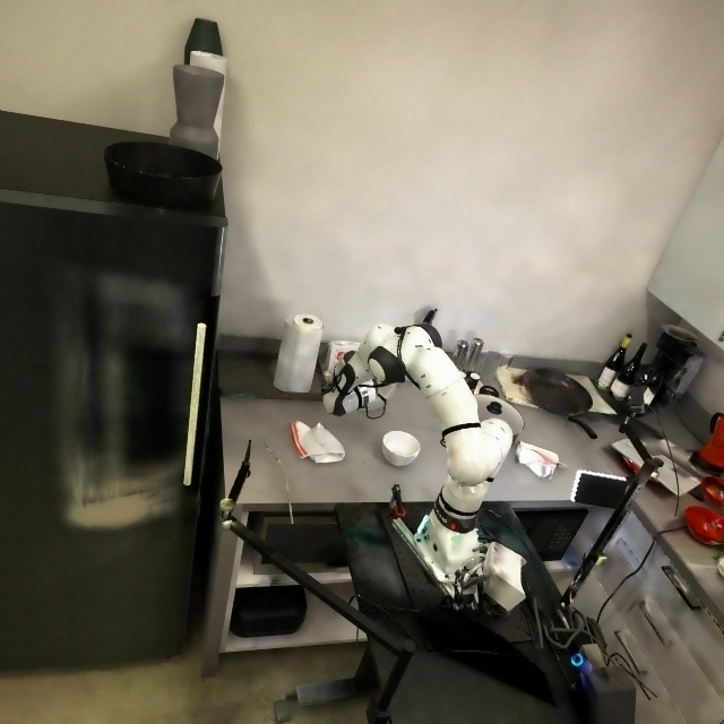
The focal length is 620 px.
Guess how far the white boxy block seen at column 494, row 583 is from the lens. Answer in meters. Reply in plain English.
Around 1.52 m.
What distance separates the white paper towel roll seen at column 289, row 371 from the camera? Answer in meters. Reply in plain English.
Around 2.28 m.
What's the as-the-crow-flies distance from the white boxy block seen at column 494, row 583 to the drawer seen at column 638, row 613? Answer in meters. Reply in plain English.
I'd say 1.05 m.
Between the drawer seen at column 638, row 613 and the wine bottle seen at column 605, row 376, how much farther out is the latter? Answer in meters. Reply in plain English.
The wine bottle seen at column 605, row 376 is 0.64 m farther back.
Find the distance between the black round pan seen at column 163, row 163 and the camera. Answer in meters. Reply in plain English.
The black round pan seen at column 163, row 163 sits about 1.64 m away.
how far is it the white paper towel roll seen at column 289, row 371 to the wine bottle seen at column 605, row 376
Answer in meters. Reply in plain English.
Looks like 1.52 m.
